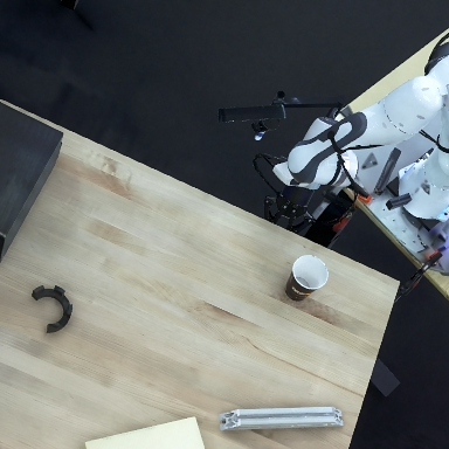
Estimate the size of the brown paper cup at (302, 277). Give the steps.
Actual size ≈ 11.7 cm
Opposite edges: (285, 290), (323, 263)
Size in the image = sqrt((323 - 285)^2 + (290 - 263)^2) = 47 px
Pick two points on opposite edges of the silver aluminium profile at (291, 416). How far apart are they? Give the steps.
Actual size ≈ 29.4 cm
Opposite edges: (218, 420), (341, 415)
Size in the image = sqrt((341 - 218)^2 + (420 - 415)^2) = 123 px
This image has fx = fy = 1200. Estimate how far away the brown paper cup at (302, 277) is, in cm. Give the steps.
Distance from the camera = focal length * actual size / size in the image = 1200 * 11.7 / 47 = 298.7 cm
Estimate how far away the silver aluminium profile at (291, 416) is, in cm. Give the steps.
Distance from the camera = focal length * actual size / size in the image = 1200 * 29.4 / 123 = 286.8 cm
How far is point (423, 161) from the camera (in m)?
3.21
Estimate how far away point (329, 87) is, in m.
4.38
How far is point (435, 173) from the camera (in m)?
3.10
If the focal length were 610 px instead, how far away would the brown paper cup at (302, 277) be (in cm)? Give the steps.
Distance from the camera = focal length * actual size / size in the image = 610 * 11.7 / 47 = 151.9 cm
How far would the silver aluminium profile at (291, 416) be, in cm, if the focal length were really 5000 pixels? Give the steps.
Distance from the camera = focal length * actual size / size in the image = 5000 * 29.4 / 123 = 1195.1 cm
